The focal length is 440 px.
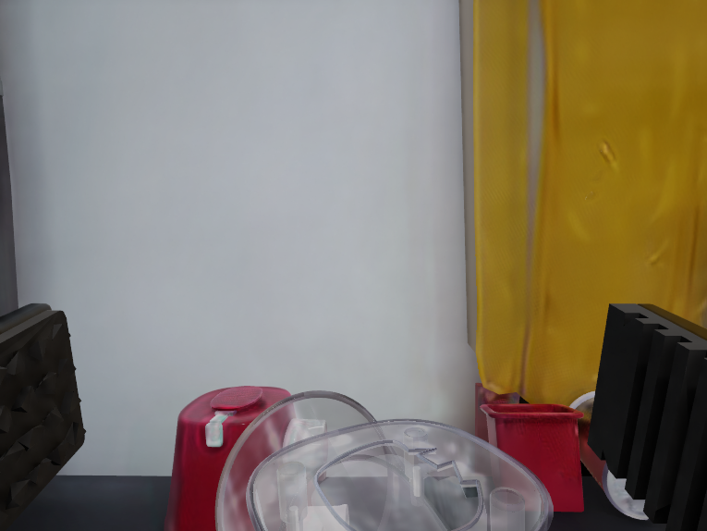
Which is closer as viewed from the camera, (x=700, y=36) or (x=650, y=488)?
(x=650, y=488)

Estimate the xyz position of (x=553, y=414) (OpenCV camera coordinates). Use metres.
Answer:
(0.150, 0.112, 0.333)

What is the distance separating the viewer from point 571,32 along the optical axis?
1.220 feet

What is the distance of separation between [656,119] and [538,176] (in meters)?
0.105

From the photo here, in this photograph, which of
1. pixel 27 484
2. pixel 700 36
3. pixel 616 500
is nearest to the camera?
pixel 27 484

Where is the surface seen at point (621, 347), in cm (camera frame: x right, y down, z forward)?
(3.8, 1.2, 6.3)

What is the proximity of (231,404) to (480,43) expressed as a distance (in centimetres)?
35.5

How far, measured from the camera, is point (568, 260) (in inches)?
15.20

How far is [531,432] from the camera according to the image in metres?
0.337

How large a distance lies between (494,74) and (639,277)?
0.701ft

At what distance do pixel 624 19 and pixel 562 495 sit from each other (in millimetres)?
382

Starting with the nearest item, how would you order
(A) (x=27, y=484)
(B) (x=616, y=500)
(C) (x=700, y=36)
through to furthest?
(A) (x=27, y=484) → (B) (x=616, y=500) → (C) (x=700, y=36)

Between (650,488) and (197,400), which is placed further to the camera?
(197,400)

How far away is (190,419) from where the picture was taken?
312 millimetres

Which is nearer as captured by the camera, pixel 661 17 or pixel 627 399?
pixel 627 399

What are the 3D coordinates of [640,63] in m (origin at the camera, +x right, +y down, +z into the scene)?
(0.239, -0.168, 0.368)

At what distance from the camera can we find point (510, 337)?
0.396 metres

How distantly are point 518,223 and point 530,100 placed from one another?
10.5 cm

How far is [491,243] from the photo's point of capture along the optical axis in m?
0.391

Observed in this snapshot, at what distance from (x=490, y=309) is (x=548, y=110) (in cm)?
17.8

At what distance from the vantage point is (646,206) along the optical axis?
0.377 meters

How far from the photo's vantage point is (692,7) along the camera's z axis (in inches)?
14.24

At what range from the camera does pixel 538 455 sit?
13.16 inches
